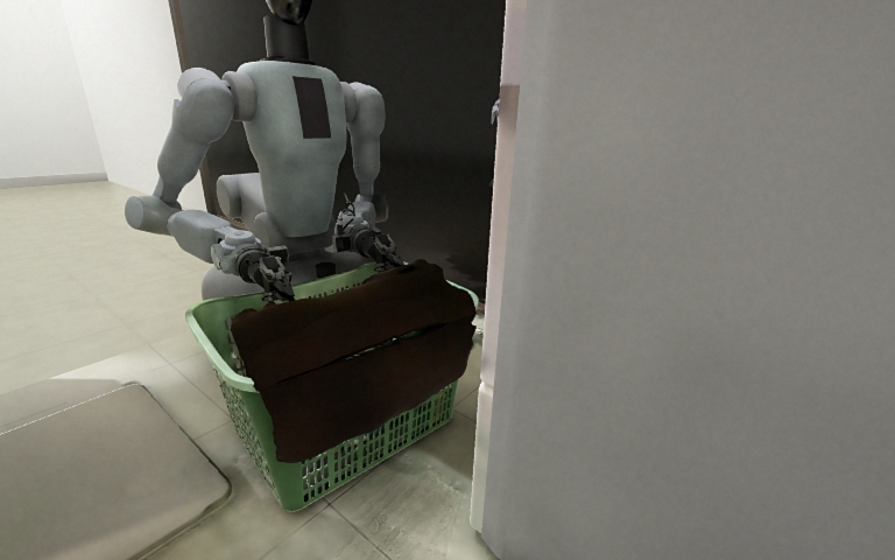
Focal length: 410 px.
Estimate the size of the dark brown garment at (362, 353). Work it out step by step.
Physical span ≈ 43.7 cm
Edges: (256, 391), (475, 314)
Span in the image = √((475 − 256)² + (391 − 314)²) = 232 px
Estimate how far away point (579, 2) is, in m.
0.402
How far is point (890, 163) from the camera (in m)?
0.305
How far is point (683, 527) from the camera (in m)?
0.485
